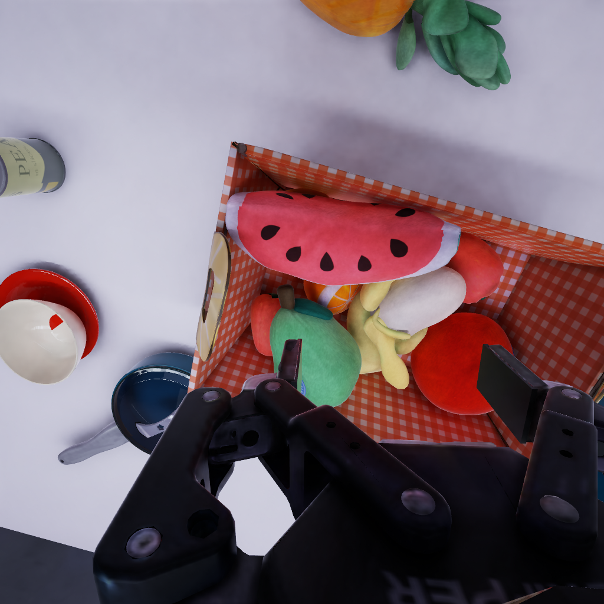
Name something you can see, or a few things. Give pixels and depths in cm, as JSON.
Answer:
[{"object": "orange plush pineapple", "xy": [460, 30], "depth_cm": 21.0}, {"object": "small teal pan", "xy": [102, 439], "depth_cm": 37.8}, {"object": "cream bowl", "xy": [21, 355], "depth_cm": 34.6}, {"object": "watermelon plush toy", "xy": [344, 244], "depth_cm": 21.0}]

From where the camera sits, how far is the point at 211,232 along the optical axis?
0.318 m

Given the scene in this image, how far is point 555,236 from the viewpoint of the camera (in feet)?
0.667

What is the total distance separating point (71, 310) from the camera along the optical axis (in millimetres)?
352

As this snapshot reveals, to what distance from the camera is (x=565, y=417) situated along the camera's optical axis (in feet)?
0.305

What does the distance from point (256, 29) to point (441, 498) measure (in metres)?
0.308

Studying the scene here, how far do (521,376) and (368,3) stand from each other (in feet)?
0.690

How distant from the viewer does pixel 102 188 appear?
310 millimetres

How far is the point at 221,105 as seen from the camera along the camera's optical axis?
281 mm

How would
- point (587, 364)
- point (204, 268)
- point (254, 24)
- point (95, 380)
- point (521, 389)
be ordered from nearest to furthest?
point (521, 389)
point (587, 364)
point (254, 24)
point (204, 268)
point (95, 380)

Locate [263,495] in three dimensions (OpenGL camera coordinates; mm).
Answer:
(-45, -227, -428)

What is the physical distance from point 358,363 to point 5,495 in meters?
0.498

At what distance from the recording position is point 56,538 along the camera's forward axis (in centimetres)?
48.1

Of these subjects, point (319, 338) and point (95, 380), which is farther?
point (95, 380)

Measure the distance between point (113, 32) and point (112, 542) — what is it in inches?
13.08

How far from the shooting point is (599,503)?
7.6cm

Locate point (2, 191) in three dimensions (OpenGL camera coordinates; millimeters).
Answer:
(-209, 77, -255)

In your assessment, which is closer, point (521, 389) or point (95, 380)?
point (521, 389)
